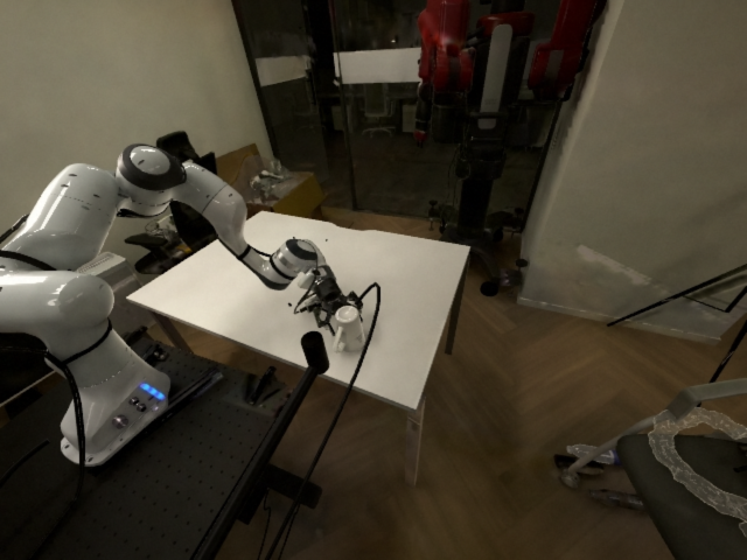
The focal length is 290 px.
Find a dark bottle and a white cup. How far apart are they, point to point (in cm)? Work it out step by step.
Dark bottle: at (619, 502), depth ~ 109.4 cm
White cup: at (346, 341), depth ~ 85.0 cm
Difference in the image plane ~ 121.0 cm
Depth difference = 109.4 - 85.0 = 24.4 cm
Distance = sqrt(difference in the image plane**2 + depth difference**2) = sqrt(121.0**2 + 24.4**2) = 123.4 cm
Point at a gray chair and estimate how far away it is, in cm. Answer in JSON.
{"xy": [665, 505], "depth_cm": 78.5}
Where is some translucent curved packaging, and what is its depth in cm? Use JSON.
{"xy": [679, 470], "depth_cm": 79.6}
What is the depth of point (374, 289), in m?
1.098
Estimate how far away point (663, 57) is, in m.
1.078
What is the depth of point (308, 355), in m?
0.412
